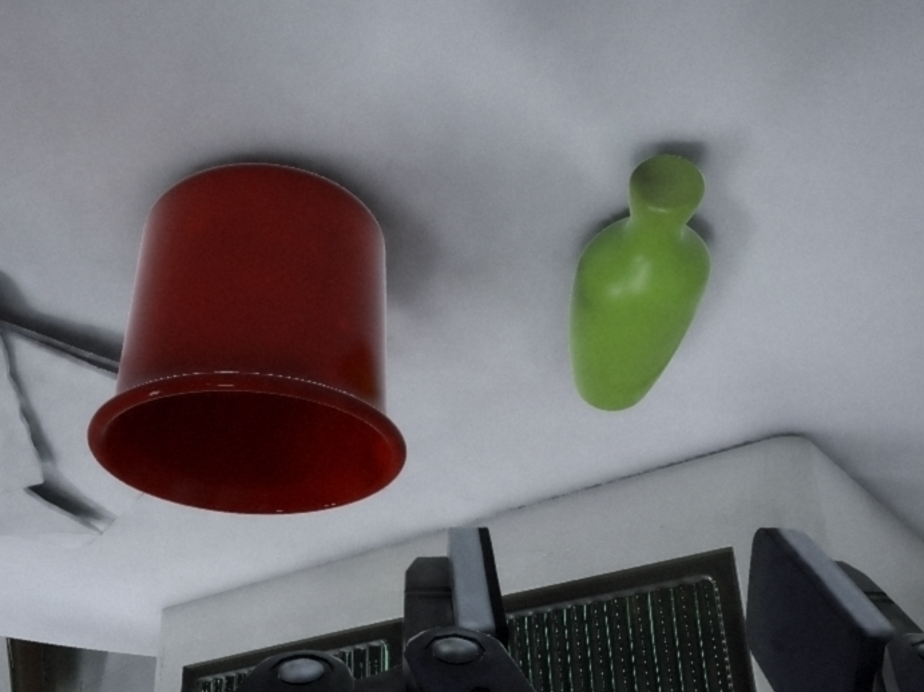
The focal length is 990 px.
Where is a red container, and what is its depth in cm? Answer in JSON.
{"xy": [273, 301], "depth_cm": 26.9}
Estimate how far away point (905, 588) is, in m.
0.519
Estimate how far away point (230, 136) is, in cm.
28.7
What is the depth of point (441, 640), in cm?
11.8
